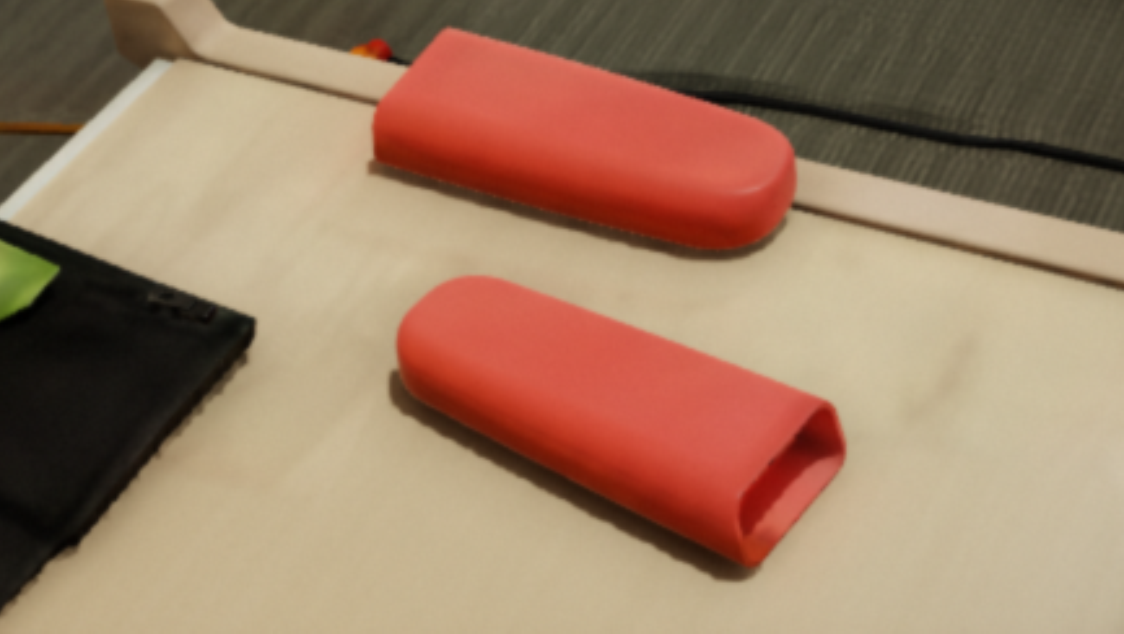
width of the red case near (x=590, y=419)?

I'd estimate 0.041 meters.

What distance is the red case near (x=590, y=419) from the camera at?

The red case near (x=590, y=419) sits about 0.515 meters away.

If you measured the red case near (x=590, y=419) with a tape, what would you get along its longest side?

It's 0.109 meters long.

